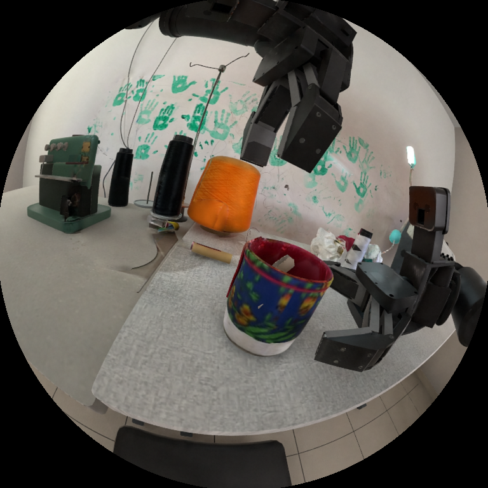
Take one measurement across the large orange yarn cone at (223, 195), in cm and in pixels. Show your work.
Actual size: about 14.4 cm
Opposite edges: (195, 188), (254, 203)
Size in pixels = sqrt((254 - 195)^2 + (203 - 188)^2) = 61 px
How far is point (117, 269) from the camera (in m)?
0.195
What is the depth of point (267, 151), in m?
0.148
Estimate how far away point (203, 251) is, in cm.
27.5
